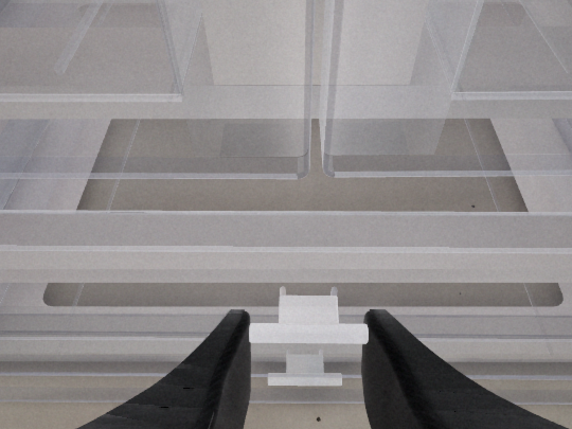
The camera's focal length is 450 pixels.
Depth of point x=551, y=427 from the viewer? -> 2.5 inches
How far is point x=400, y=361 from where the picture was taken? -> 3.4 inches
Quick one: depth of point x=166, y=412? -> 2.7 inches
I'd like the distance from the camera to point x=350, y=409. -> 8.0 inches
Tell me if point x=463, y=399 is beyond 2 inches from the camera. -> yes
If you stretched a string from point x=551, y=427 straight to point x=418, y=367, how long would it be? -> 1.0 inches
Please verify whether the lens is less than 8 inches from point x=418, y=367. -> yes
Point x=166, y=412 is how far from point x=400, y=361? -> 1.8 inches
